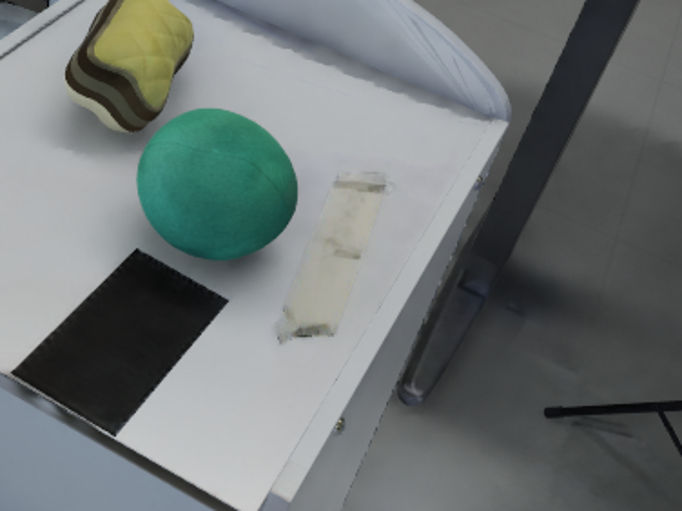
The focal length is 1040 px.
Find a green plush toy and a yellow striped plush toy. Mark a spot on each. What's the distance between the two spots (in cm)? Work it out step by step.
Green plush toy: pixel (216, 209), depth ≈ 42.5 cm
Yellow striped plush toy: pixel (129, 31), depth ≈ 49.6 cm
Difference across the image ≈ 9.5 cm
Depth difference = 49.6 - 42.5 = 7.1 cm
Total distance = sqrt(difference across the image^2 + depth difference^2) = sqrt(9.5^2 + 7.1^2) = 11.9 cm
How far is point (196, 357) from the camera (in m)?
0.421
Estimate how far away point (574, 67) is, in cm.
142.0
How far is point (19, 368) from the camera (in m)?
0.402
